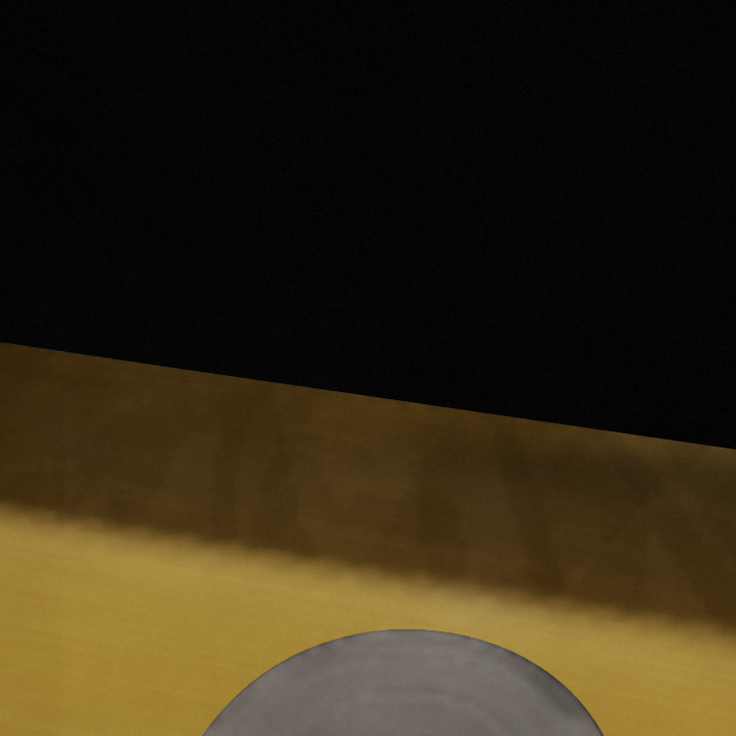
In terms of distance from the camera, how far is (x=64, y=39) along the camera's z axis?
23.9 centimetres

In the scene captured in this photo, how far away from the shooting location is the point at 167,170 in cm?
25.4

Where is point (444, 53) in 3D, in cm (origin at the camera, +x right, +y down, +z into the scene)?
(1.6, -6.4, 21.7)

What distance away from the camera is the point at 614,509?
247 millimetres

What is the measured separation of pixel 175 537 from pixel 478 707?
0.506ft

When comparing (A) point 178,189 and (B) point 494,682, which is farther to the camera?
(A) point 178,189

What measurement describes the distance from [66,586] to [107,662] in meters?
0.02

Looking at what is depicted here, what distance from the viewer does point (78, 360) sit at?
0.30 m

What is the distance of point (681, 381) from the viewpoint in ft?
0.83

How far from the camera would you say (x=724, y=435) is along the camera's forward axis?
0.26 meters

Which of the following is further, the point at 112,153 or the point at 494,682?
the point at 112,153

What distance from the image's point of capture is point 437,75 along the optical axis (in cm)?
22.1

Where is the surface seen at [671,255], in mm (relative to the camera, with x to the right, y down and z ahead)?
(68, -25, 232)

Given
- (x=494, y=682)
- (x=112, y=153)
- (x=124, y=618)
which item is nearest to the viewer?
(x=494, y=682)

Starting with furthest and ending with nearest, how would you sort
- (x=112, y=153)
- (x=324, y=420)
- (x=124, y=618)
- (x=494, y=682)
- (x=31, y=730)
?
(x=324, y=420), (x=112, y=153), (x=124, y=618), (x=31, y=730), (x=494, y=682)

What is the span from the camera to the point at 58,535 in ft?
0.82

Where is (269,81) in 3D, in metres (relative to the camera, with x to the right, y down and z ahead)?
(-0.021, -0.062, 0.232)

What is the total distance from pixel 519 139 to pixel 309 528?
0.10 m

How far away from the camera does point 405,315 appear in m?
0.26

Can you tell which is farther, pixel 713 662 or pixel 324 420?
pixel 324 420

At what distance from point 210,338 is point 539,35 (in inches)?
4.81

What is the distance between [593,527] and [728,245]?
0.233ft

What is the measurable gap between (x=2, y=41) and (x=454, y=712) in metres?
0.20
